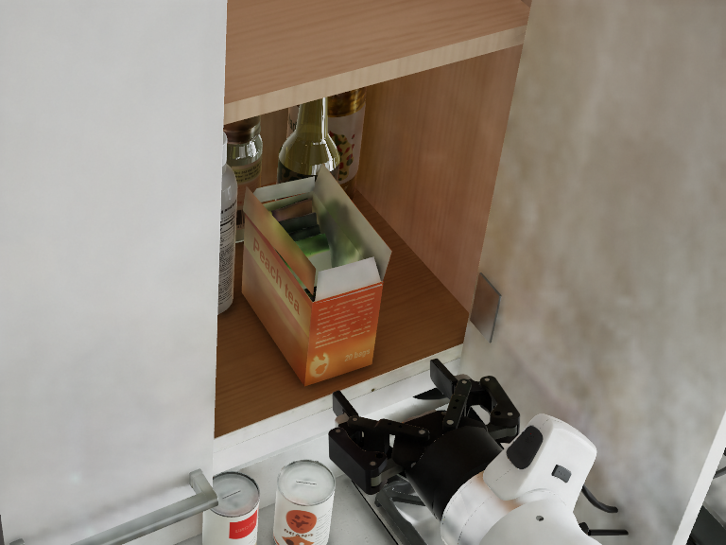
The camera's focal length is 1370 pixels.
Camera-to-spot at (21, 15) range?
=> roughly 80.5 centimeters
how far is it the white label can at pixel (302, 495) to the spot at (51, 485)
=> roughly 66.5 centimeters
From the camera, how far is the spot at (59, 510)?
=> roughly 111.3 centimeters
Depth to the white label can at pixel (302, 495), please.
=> roughly 172.0 centimeters
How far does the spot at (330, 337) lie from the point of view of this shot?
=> roughly 122.4 centimeters
